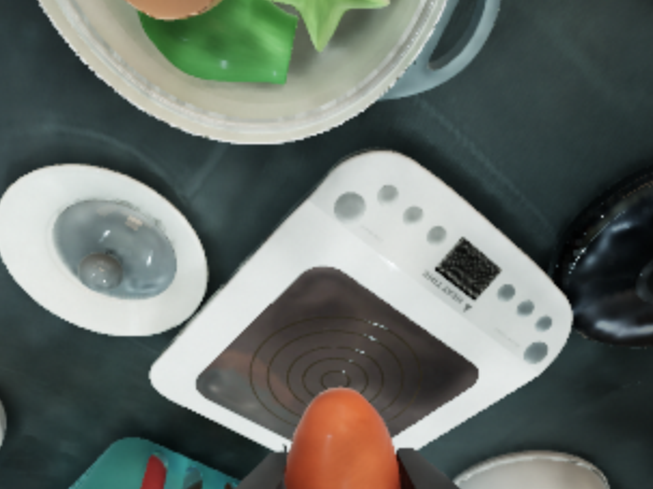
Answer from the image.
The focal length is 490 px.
Going straight from the white toy induction cooker at <432, 306> to the spot at <457, 403> covers 2.8 inches.
In this photo, of the black pot lid at <634, 240> and the spot at <496, 462>, the one closer to the camera is the black pot lid at <634, 240>.
The distance between the lens and the spot at <50, 406> is 12.6 inches.
Comparing how far the spot at <87, 401> and the white toy induction cooker at <432, 306> are from the camera, the nearer is the white toy induction cooker at <432, 306>.
The range from the camera to the spot at <567, 309> is 9.2 inches.
Of the pair the spot at <520, 472> and the spot at <229, 414>, the one farther out is the spot at <520, 472>.
The range from the camera to the spot at <457, 403> is 10.1 inches.
The distance of the black pot lid at <634, 240> from the spot at <50, 406> is about 14.0 inches.
